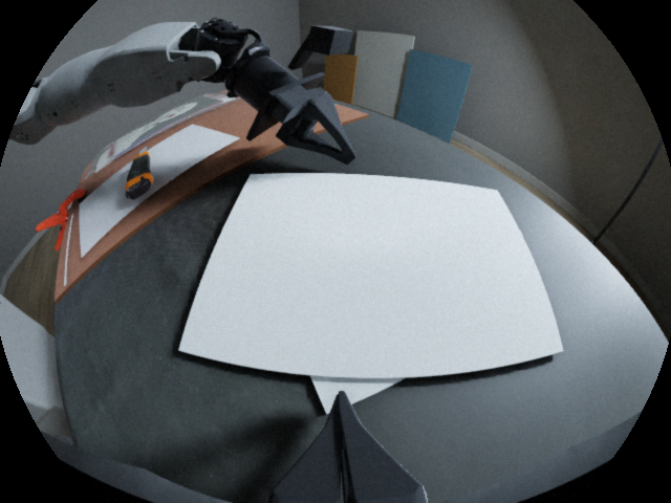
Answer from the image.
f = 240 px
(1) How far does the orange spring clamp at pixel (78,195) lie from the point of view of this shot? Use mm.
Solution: 256
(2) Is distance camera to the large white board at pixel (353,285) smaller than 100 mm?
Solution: No.
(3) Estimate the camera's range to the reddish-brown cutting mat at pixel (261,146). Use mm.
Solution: 302
